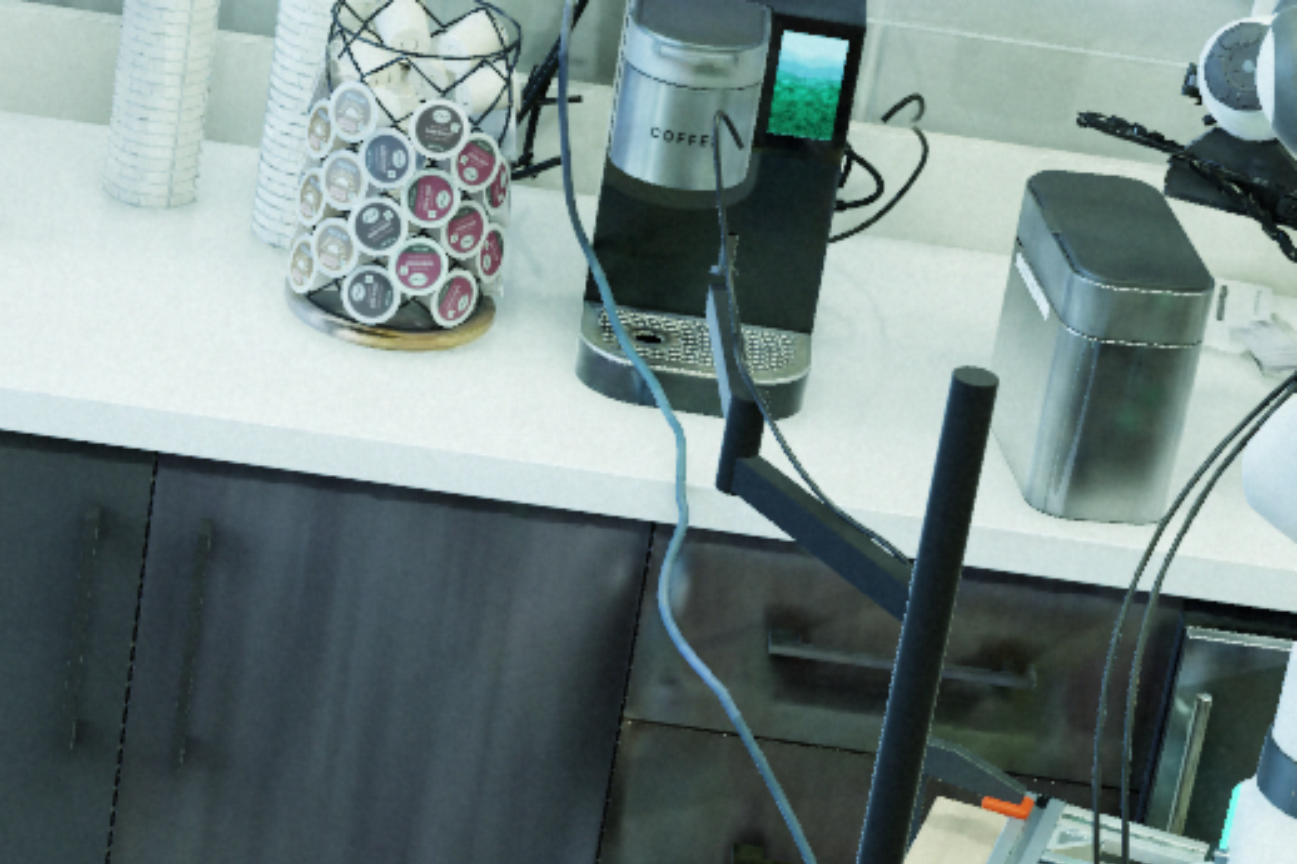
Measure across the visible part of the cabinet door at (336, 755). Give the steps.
Real span ≈ 41.3 cm
Opposite edges: (125, 725), (605, 793)
Apparent span = sqrt((605 - 125)^2 + (793 - 725)^2) = 485 px
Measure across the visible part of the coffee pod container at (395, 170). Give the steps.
Real span ≈ 18.0 cm
Opposite edges: (301, 160), (510, 184)
Apparent span = sqrt((510 - 301)^2 + (184 - 160)^2) = 210 px
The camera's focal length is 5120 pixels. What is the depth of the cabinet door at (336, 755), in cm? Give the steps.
Distance = focal length * real span / apparent span = 5120 * 41.3 / 485 = 436.0 cm
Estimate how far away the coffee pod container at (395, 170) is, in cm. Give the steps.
Distance = focal length * real span / apparent span = 5120 * 18.0 / 210 = 438.9 cm
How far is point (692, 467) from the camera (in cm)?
426.1
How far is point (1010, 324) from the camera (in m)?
4.375
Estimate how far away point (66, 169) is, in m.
4.650
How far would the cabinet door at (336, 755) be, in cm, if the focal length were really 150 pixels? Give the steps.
Distance = focal length * real span / apparent span = 150 * 41.3 / 485 = 12.8 cm
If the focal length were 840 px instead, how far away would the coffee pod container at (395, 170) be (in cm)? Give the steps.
Distance = focal length * real span / apparent span = 840 * 18.0 / 210 = 72.0 cm
